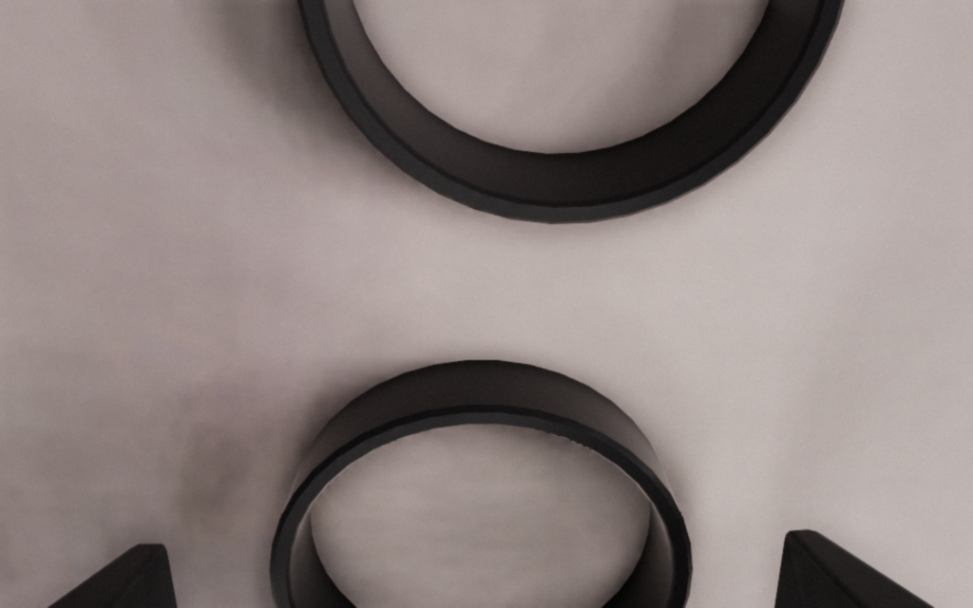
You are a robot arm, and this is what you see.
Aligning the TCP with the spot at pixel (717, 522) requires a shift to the right.
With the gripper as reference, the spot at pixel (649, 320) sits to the right.
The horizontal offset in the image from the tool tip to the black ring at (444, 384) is 0.003 metres left.
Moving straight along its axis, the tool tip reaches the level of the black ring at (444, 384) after 0.005 metres.
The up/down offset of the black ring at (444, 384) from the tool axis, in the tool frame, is 0.021 metres up.
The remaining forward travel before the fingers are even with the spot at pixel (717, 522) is 0.010 metres.
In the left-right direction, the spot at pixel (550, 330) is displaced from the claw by 0.008 metres right.
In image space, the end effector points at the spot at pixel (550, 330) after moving up.
